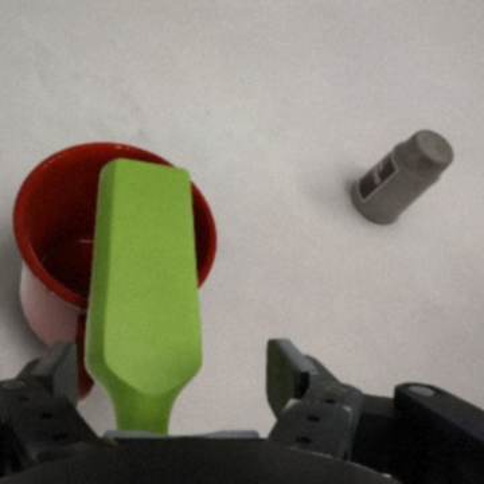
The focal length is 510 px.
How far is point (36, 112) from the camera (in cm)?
35.3
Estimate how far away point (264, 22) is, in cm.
48.8
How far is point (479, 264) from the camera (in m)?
0.405
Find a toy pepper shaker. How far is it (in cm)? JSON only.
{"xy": [395, 191], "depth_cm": 36.6}
